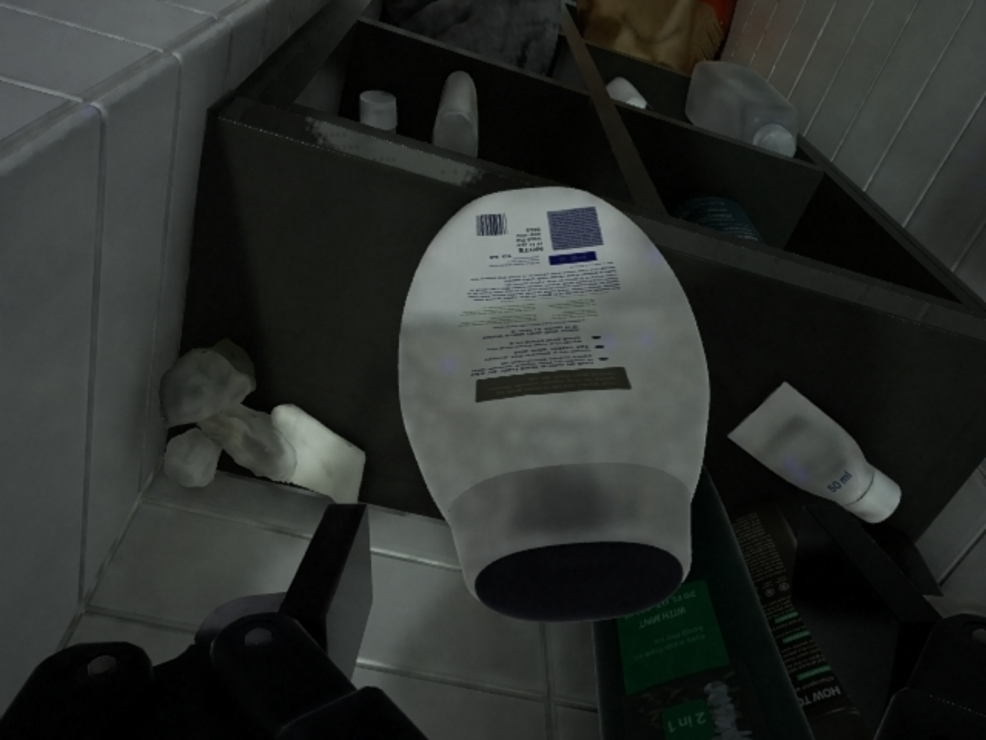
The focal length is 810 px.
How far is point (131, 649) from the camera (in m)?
0.104
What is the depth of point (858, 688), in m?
0.127
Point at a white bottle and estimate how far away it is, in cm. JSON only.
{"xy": [489, 309], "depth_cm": 30.7}
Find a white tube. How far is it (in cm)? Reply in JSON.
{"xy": [774, 427], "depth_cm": 44.4}
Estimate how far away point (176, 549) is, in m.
0.415
